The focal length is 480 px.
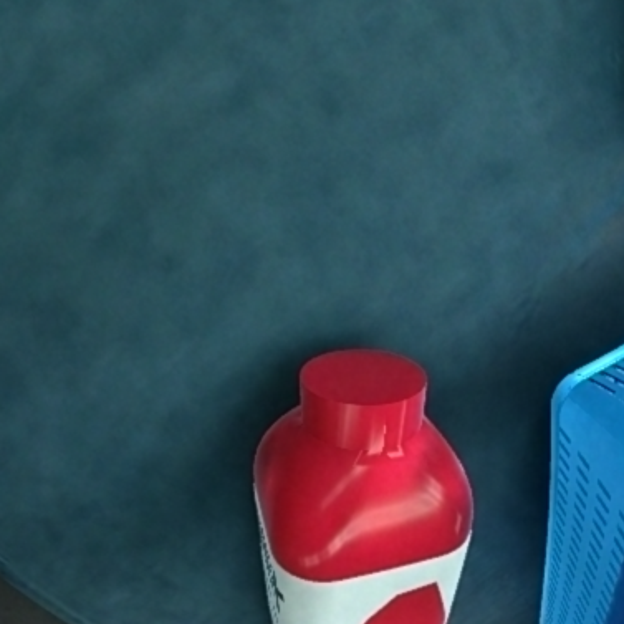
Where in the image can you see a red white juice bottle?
(406,512)

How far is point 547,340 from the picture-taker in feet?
0.587

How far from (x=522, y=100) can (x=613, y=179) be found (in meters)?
0.055

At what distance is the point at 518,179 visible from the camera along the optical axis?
154 mm

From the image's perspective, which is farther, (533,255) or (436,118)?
(533,255)

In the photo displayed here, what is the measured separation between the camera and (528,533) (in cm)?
22.0

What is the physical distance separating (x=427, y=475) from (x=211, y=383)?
7.5 cm

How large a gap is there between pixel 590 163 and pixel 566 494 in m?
0.142

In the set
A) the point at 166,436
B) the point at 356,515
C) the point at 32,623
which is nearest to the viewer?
the point at 356,515

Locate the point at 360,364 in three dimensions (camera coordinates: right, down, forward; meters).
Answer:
(0.013, 0.015, 0.133)

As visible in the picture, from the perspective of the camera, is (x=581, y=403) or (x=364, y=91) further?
(x=581, y=403)

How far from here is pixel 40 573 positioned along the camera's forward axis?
15.7cm

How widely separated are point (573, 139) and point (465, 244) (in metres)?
0.062

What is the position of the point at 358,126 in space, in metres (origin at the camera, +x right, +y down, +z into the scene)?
(0.013, -0.056, 0.137)

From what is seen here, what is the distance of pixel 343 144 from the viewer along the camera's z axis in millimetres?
137

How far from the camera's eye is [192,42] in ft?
0.388

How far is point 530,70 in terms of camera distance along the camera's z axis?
0.465 feet

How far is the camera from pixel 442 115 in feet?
0.462
